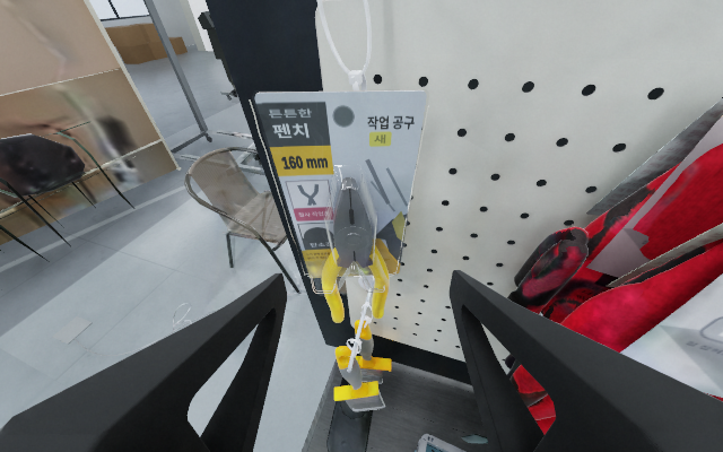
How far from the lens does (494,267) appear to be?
9.46 inches

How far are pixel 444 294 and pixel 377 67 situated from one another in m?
0.230

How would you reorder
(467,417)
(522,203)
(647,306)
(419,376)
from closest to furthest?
(647,306)
(522,203)
(467,417)
(419,376)

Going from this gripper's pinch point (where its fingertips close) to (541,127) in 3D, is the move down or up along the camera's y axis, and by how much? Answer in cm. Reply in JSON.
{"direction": "up", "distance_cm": 8.4}

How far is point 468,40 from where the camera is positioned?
0.464 feet

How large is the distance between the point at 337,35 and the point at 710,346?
0.226 metres

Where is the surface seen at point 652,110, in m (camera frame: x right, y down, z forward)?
(0.152, -0.060, 0.136)

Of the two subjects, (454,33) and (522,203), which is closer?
(454,33)

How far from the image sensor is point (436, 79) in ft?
0.518

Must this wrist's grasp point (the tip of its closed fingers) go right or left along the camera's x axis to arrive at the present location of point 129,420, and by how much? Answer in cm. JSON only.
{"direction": "left", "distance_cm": 4.1}

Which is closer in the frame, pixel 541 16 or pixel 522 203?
pixel 541 16

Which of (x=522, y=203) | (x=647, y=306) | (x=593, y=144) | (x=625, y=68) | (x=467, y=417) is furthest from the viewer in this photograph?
(x=467, y=417)

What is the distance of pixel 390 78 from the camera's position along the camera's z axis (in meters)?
0.166

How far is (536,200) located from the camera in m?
0.187

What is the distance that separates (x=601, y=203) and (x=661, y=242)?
0.116 ft

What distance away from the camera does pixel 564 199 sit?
18.0cm

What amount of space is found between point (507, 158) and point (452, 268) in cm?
12.1

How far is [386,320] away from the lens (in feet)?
1.206

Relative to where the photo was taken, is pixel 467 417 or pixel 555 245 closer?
pixel 555 245

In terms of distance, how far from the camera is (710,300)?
3.56 inches

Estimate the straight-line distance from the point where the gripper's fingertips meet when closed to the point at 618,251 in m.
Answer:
0.141

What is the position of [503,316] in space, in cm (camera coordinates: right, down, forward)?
(3.9, 2.5, 7.2)

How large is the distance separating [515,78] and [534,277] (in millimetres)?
122

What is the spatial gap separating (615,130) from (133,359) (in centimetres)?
22.7

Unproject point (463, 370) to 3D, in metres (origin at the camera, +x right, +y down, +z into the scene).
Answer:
(0.213, 0.300, 0.546)

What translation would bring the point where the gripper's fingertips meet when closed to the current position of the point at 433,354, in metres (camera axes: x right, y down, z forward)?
(0.144, 0.238, 0.422)

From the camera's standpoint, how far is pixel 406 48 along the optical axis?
0.500 ft
